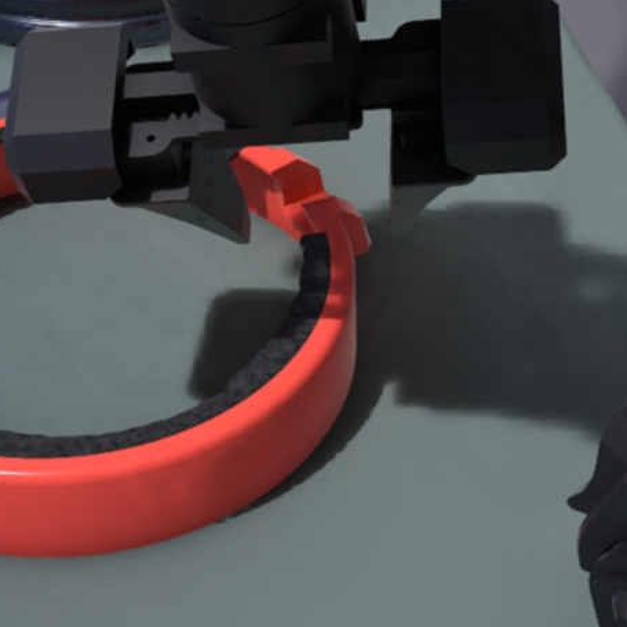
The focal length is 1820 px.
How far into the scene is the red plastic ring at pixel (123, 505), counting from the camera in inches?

Roughly 25.5 inches.

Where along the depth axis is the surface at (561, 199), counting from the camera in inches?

Roughly 32.0 inches.

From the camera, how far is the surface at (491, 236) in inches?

Roughly 31.3 inches.

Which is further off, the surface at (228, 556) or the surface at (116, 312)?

The surface at (116, 312).

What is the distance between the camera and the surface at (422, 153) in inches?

Roughly 24.1 inches.

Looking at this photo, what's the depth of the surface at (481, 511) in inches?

Roughly 26.6 inches.

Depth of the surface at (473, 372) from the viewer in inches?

Roughly 28.8 inches.

